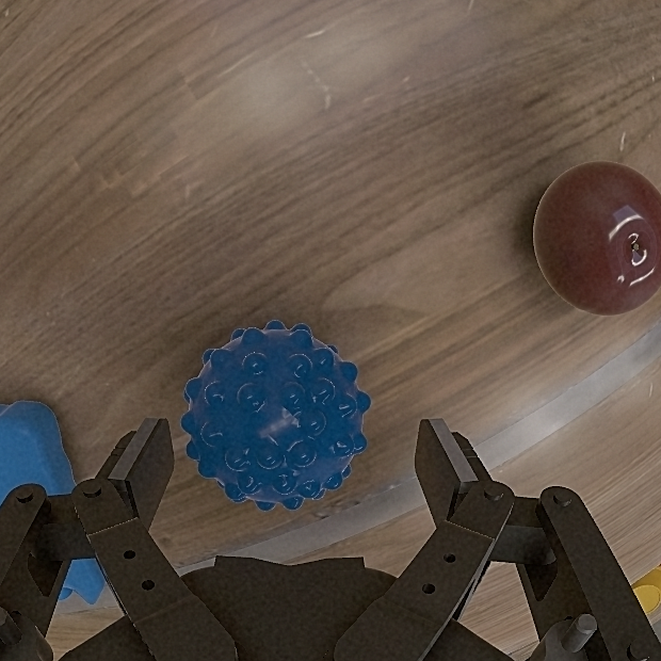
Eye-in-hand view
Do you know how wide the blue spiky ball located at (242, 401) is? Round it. 0.06 meters
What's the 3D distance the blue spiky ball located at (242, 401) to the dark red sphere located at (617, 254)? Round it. 0.12 meters
